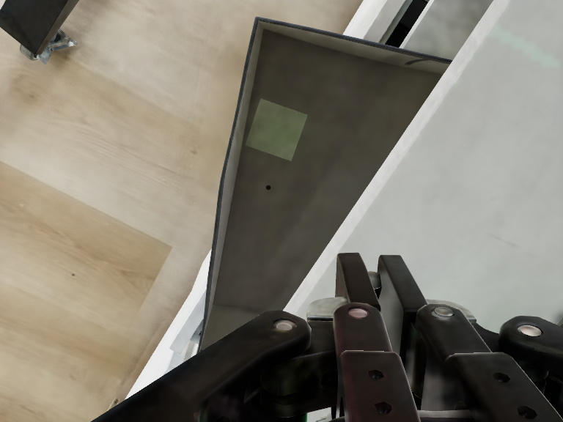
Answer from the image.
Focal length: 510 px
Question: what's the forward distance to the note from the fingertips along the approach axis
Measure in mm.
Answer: ~357 mm

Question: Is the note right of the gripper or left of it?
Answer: left

